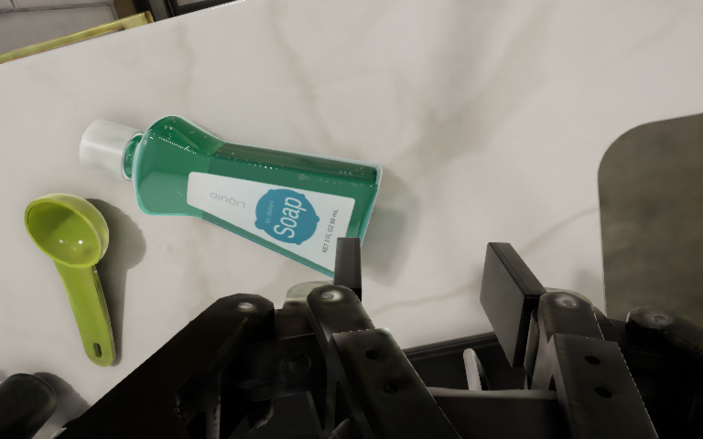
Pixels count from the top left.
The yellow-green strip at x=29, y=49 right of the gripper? no
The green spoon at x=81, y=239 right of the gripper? no
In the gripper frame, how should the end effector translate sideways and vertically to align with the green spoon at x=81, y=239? 16.1 cm to the left, then 2.8 cm down
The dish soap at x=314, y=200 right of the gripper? no
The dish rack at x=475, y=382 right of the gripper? yes
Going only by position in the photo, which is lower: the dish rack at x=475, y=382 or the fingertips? the dish rack at x=475, y=382
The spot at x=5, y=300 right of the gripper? no
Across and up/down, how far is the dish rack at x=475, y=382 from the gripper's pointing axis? 3.1 cm to the right, then 6.6 cm down
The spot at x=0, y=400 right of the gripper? no
